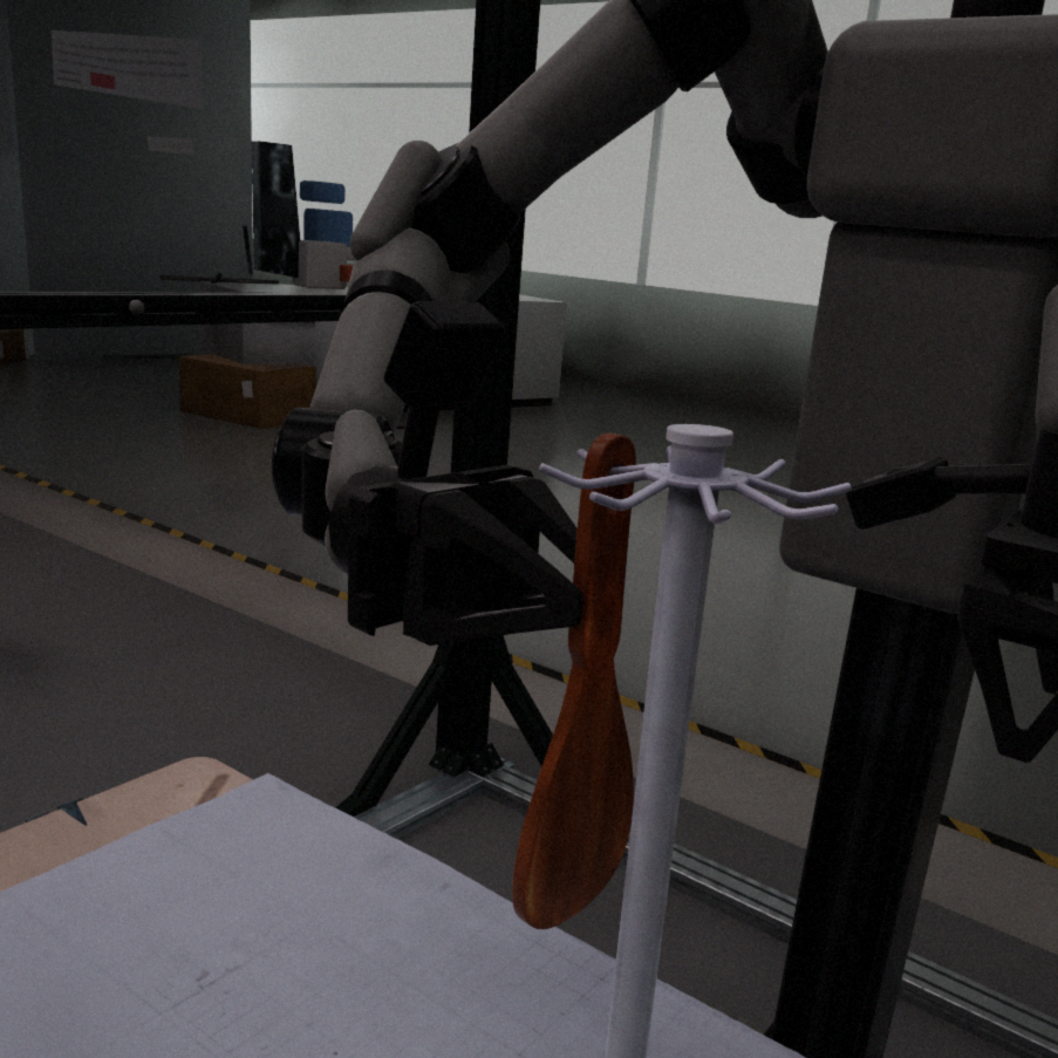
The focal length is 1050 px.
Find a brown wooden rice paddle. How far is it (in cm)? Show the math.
Pixel: (586, 765)
Edge pixels: (558, 925), (630, 521)
Span in the image = √((630 - 558)² + (925 - 521)²) = 410 px
True span ≈ 18.6 cm
Depth = focal length × true span / span in the image = 1050 × 18.6 / 410 = 47.6 cm
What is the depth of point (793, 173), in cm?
83.9
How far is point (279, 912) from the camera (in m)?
0.780
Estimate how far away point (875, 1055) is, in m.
1.149
